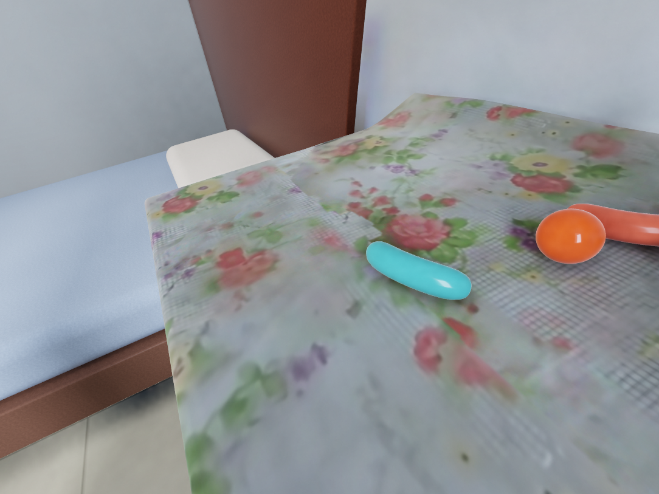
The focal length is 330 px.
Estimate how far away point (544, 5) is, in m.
0.349
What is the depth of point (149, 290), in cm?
78.5
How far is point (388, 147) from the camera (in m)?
0.392
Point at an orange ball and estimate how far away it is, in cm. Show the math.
Pixel: (579, 234)
Endpoints: (570, 208), (570, 263)
Size in pixels = 263 - 208 = 55 px
True size ≈ 3.2 cm
Distance from the camera = focal length × true size / size in pixels = 330 × 3.2 / 55 = 19.2 cm
